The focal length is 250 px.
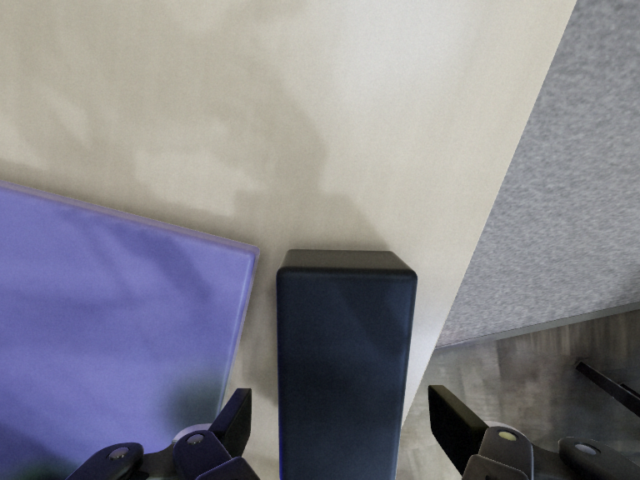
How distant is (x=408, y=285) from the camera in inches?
5.16

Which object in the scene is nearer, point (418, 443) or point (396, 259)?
point (396, 259)

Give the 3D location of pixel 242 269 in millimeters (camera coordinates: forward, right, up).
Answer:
(153, -47, -17)

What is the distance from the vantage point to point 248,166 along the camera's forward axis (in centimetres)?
16.3

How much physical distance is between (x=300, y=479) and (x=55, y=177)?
24.7 centimetres

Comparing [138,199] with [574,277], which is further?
[574,277]

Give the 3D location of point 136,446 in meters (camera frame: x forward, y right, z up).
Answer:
(0.077, -0.056, -0.062)

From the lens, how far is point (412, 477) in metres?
1.177

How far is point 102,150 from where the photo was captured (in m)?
0.160

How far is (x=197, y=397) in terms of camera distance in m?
0.172

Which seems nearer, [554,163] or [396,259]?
[396,259]

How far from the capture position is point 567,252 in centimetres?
94.3

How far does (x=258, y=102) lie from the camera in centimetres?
15.5

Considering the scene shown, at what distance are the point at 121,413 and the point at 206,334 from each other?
0.289 feet

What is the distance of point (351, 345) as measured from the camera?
0.454ft

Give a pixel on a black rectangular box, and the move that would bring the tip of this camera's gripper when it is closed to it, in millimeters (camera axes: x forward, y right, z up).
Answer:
[325, 296], offset (-4, -7, 55)

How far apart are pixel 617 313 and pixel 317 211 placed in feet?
4.788

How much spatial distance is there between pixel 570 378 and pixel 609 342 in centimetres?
20.7
